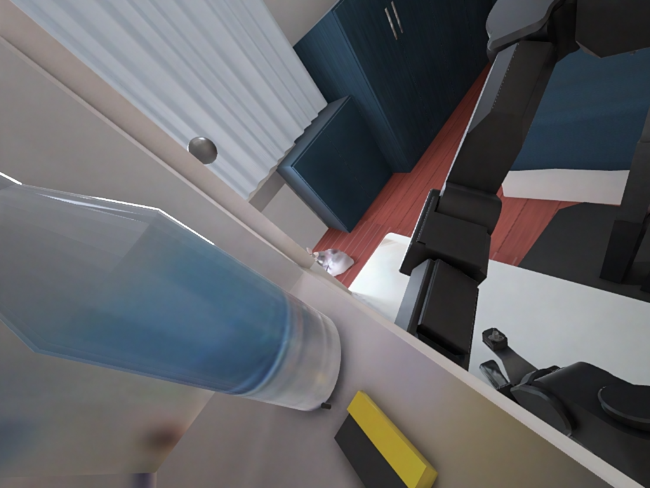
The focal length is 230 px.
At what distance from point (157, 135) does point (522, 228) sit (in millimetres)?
1748

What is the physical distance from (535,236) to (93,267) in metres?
1.75

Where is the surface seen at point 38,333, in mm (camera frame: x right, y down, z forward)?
(-86, 27, 68)

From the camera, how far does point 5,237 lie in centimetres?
6.6

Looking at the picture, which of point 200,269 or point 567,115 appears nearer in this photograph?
point 200,269

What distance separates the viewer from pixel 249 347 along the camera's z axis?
10.7 cm

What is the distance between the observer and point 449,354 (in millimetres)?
253

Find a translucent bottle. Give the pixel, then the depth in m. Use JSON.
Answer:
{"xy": [51, 286], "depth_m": 0.067}

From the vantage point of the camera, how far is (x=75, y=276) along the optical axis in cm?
6.9

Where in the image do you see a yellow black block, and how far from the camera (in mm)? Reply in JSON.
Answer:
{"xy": [368, 450], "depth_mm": 117}

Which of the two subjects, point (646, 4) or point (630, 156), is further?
point (630, 156)

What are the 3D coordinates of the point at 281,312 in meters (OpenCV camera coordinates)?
(-0.024, 0.038, 0.127)

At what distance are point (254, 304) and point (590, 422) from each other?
0.34m

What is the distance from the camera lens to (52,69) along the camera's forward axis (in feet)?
0.43

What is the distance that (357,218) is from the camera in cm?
227.1

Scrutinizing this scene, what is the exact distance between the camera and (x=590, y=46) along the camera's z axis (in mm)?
341

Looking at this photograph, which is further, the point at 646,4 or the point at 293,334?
the point at 646,4

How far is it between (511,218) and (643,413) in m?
1.55

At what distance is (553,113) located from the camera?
3.332 ft
